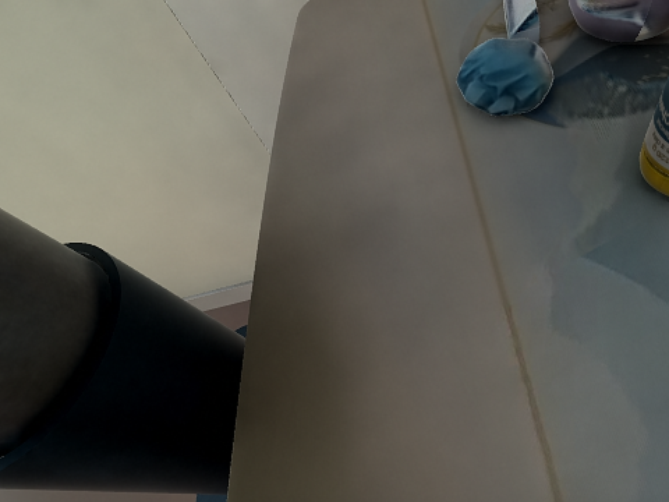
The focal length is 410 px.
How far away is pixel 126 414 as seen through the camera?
26.4cm

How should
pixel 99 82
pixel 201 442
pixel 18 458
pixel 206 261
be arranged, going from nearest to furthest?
pixel 18 458, pixel 201 442, pixel 99 82, pixel 206 261

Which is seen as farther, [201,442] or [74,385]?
[201,442]

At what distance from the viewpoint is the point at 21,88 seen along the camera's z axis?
0.682 meters

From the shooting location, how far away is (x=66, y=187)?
86.5 centimetres

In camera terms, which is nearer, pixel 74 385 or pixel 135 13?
pixel 74 385

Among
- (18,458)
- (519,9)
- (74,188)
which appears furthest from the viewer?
(74,188)

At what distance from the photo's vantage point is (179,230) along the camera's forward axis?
1001mm

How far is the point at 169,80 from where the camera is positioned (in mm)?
678

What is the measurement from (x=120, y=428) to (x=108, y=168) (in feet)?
2.273

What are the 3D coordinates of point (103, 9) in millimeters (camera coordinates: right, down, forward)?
(-311, -330, 587)

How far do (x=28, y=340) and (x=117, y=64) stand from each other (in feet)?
1.877

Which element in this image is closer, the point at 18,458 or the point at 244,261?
the point at 18,458

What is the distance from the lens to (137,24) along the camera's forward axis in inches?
23.81

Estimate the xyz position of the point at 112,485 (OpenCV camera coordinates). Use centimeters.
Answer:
(-15.3, 16.4, 29.9)

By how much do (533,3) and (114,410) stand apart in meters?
0.473

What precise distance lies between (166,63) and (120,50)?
0.062m

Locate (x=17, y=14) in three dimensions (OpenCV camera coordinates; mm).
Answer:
(-424, -319, 591)

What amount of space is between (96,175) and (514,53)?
800mm

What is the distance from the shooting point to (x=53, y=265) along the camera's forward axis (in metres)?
0.243

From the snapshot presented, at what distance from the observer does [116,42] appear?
626 mm

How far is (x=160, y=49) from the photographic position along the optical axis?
25.03 inches

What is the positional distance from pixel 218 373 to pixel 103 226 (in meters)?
0.780
